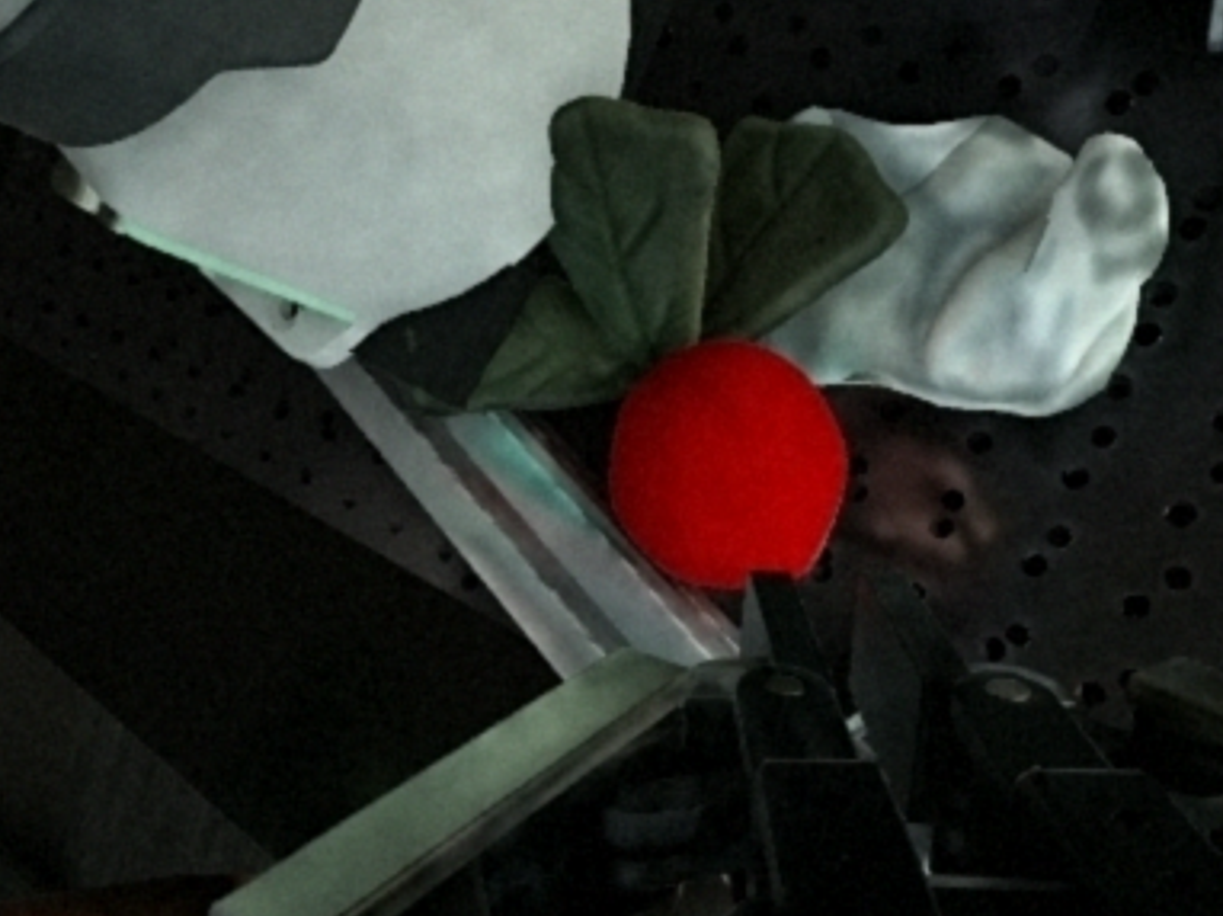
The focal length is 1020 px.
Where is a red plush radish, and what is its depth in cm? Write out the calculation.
Location: (629, 206)
Opposite edges: (608, 479), (799, 122)
Apparent size = sqrt((799 - 608)^2 + (479 - 122)^2) = 405 px
Real size: about 11.6 cm
Distance = focal length * real size / apparent size = 1020 * 11.6 / 405 = 29.2 cm
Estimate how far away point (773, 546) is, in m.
0.26
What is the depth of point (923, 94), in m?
0.29
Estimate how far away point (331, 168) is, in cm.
24.6
